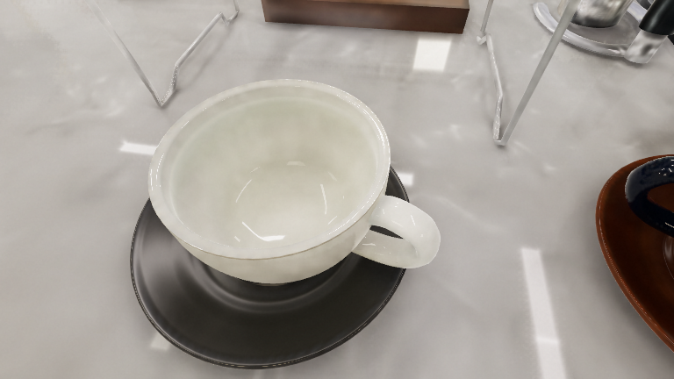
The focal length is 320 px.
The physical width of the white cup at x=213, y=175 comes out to 9.9 centimeters.
